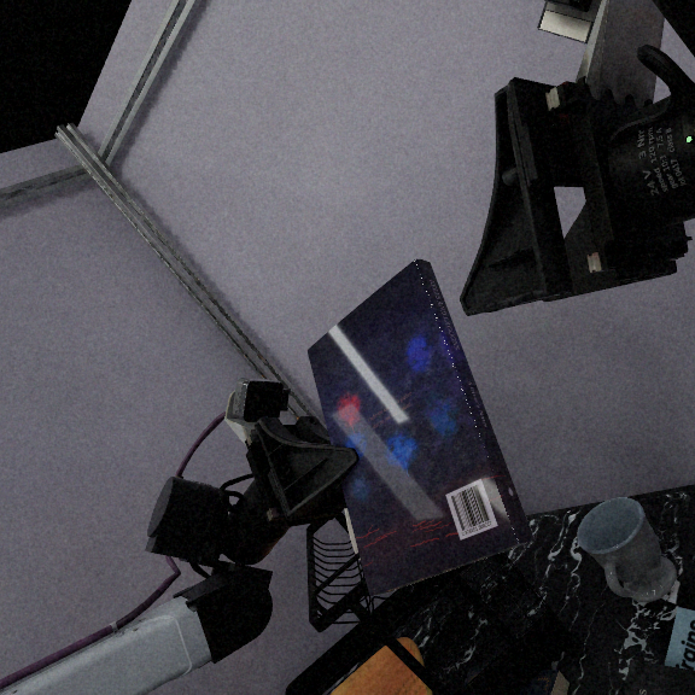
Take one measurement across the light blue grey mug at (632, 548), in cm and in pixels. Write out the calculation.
Real span ≈ 7.2 cm
Edge pixels: (602, 566), (656, 536)
Span in pixels = √((656 - 602)² + (566 - 536)²) = 62 px
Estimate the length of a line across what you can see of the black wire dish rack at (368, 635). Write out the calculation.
Real span ≈ 31.6 cm
Edge pixels: (308, 608), (577, 644)
Span in pixels = √((577 - 308)² + (644 - 608)²) = 271 px
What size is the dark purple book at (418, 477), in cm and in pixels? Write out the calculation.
Real span ≈ 21.6 cm
Edge pixels: (355, 309), (453, 569)
Span in pixels = √((453 - 355)² + (569 - 309)²) = 278 px
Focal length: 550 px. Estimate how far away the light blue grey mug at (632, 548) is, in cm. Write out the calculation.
Distance from the camera = focal length × real span / span in pixels = 550 × 7.2 / 62 = 63.9 cm
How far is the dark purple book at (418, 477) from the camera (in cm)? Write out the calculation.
Distance from the camera = focal length × real span / span in pixels = 550 × 21.6 / 278 = 42.7 cm
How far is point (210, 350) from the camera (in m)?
1.015
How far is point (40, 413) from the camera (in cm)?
80.3
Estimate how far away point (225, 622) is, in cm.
48.5
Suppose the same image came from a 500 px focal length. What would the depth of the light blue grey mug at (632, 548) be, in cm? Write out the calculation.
Distance from the camera = focal length × real span / span in pixels = 500 × 7.2 / 62 = 58.1 cm
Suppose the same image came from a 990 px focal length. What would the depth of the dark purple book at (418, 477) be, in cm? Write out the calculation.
Distance from the camera = focal length × real span / span in pixels = 990 × 21.6 / 278 = 76.9 cm
